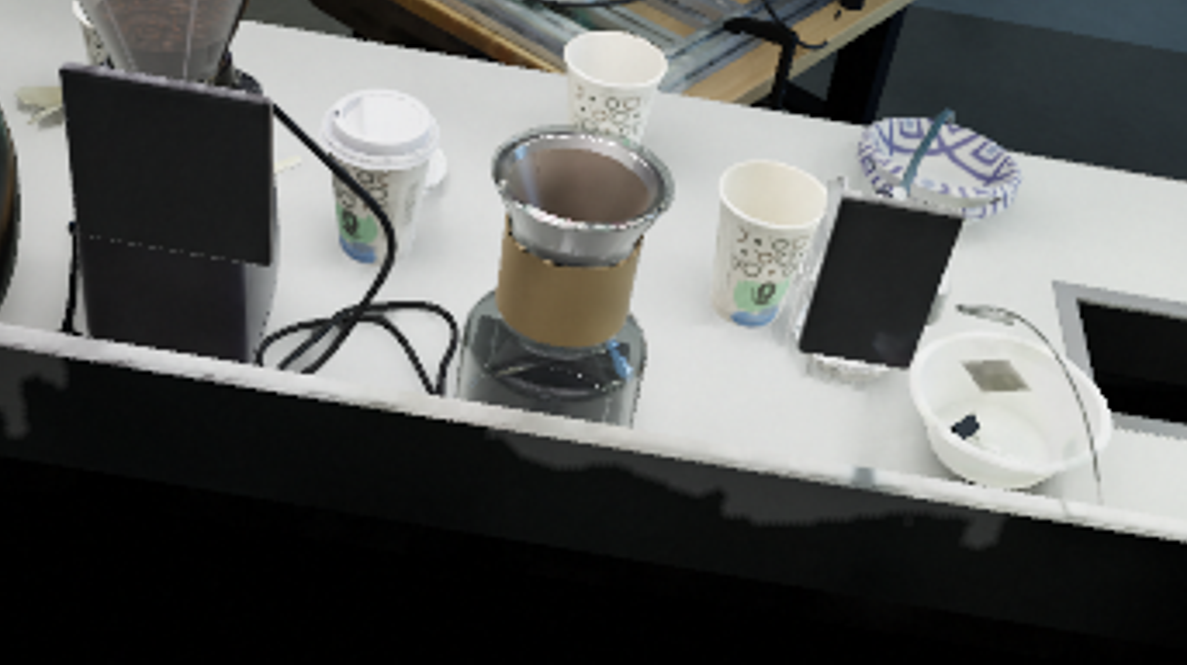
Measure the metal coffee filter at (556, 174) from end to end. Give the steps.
Real size ≈ 10.8 cm
Edge pixels: (495, 165), (667, 193)
Size in pixels = √((667 - 495)² + (193 - 165)²) = 174 px
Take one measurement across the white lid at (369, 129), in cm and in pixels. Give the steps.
Real size ≈ 8.9 cm
Edge pixels: (319, 129), (436, 129)
Size in pixels = 436 - 319 = 117 px
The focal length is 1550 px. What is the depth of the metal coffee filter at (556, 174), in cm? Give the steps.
Distance from the camera = focal length · real size / size in pixels = 1550 · 10.8 / 174 = 96.2 cm
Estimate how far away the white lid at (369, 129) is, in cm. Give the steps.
Distance from the camera = focal length · real size / size in pixels = 1550 · 8.9 / 117 = 117.9 cm
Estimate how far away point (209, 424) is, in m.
1.01
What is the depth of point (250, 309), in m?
1.10
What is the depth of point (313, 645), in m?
1.17
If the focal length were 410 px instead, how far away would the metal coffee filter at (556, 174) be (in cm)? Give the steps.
Distance from the camera = focal length · real size / size in pixels = 410 · 10.8 / 174 = 25.4 cm
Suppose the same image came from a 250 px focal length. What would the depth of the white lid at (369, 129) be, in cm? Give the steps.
Distance from the camera = focal length · real size / size in pixels = 250 · 8.9 / 117 = 19.0 cm
